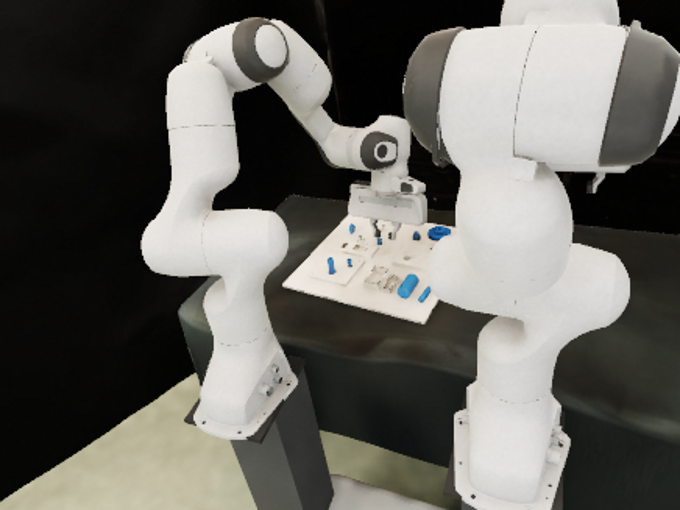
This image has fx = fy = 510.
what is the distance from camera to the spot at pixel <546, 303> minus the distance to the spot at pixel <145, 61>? -0.90 meters.
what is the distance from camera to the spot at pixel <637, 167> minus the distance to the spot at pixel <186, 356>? -0.41 meters.
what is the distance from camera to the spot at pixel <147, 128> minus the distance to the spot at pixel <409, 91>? 1.20 meters.
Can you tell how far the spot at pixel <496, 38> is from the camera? 0.41 meters.
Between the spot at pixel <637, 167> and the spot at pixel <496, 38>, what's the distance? 1.50 meters.
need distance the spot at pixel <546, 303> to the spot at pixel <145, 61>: 1.40 meters.
